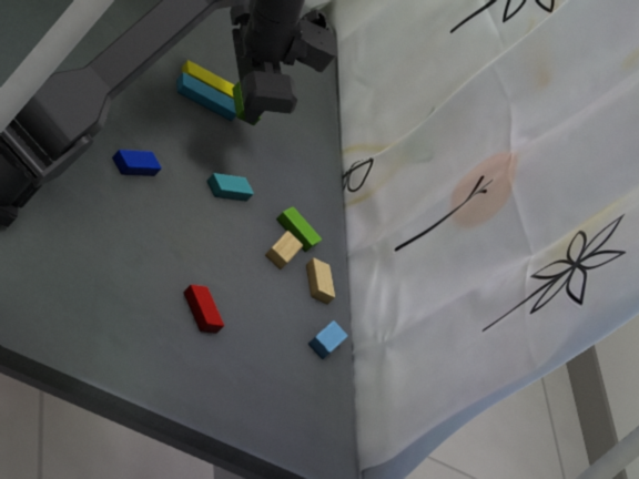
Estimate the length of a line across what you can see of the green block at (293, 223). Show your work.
Actual size ≈ 5.8 cm
Endpoints: (283, 211), (314, 246)
Size in pixels = √((314 − 283)² + (246 − 211)²) = 47 px
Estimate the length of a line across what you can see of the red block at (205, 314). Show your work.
Actual size ≈ 6.0 cm
Endpoints: (193, 285), (214, 333)
Size in pixels = √((214 − 193)² + (333 − 285)²) = 52 px
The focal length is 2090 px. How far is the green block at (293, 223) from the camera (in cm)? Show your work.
Depth = focal length × actual size ÷ size in pixels = 2090 × 5.8 ÷ 47 = 257.9 cm
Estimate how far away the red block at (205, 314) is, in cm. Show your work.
Depth = focal length × actual size ÷ size in pixels = 2090 × 6.0 ÷ 52 = 241.2 cm
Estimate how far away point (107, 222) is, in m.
2.32
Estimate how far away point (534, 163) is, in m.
2.45
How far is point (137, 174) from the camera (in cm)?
241.2
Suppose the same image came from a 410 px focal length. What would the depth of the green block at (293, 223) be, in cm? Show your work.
Depth = focal length × actual size ÷ size in pixels = 410 × 5.8 ÷ 47 = 50.6 cm
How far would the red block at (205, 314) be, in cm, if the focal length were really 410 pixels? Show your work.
Depth = focal length × actual size ÷ size in pixels = 410 × 6.0 ÷ 52 = 47.3 cm
